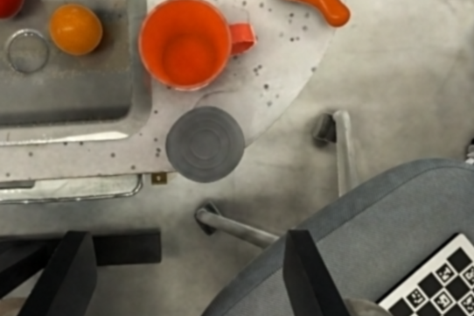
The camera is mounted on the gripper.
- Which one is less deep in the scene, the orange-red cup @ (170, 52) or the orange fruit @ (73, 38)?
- The orange-red cup.
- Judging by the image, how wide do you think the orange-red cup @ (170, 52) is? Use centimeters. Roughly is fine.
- 6 centimeters.
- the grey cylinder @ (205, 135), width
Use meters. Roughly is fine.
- 0.04 meters.
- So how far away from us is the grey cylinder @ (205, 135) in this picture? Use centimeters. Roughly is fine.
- 18 centimeters.
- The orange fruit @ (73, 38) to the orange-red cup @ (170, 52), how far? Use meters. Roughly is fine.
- 0.10 meters.
